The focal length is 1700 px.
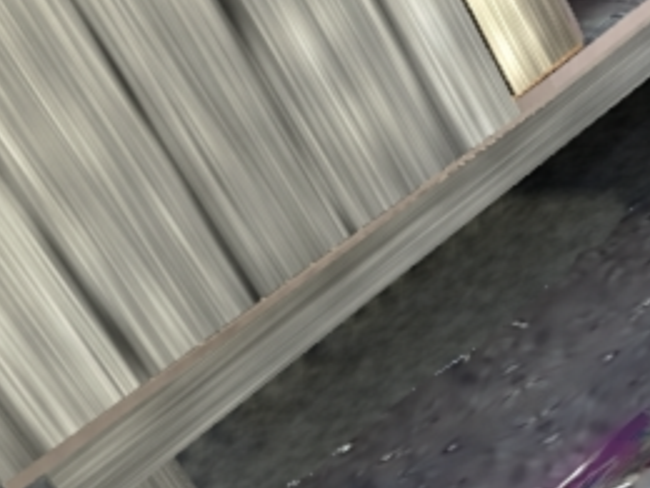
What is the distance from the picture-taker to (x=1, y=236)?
81.52 inches

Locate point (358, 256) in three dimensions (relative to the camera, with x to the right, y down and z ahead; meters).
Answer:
(0.047, 0.017, 2.329)

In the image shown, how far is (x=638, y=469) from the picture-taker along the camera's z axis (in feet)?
7.826

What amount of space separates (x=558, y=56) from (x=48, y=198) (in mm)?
711

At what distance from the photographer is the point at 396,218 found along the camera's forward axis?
2.345m

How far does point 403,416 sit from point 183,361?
0.705 m

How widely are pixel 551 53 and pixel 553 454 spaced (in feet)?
2.029

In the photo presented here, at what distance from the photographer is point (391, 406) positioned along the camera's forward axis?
9.447 ft

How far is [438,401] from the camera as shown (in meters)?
2.815

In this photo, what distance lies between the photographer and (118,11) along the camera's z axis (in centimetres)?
205.7

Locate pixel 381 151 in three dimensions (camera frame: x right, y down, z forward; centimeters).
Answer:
(7.4, -12.1, 222.6)

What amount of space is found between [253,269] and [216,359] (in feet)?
0.474

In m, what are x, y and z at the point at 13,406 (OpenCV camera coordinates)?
(-0.380, 0.199, 2.126)

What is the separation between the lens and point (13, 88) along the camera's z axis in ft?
6.674

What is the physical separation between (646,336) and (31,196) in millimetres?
1053

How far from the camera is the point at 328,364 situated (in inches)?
122.74

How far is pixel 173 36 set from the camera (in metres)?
2.089
